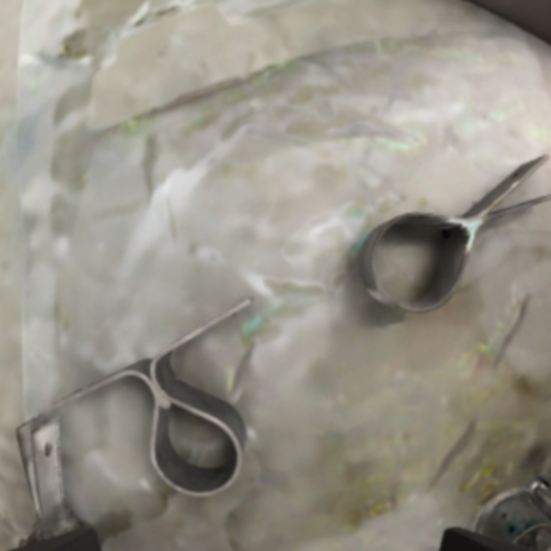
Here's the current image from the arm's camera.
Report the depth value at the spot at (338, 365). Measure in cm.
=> 17.0 centimetres
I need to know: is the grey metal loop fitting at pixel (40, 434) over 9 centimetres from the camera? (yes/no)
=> yes
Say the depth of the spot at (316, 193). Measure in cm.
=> 17.0 centimetres
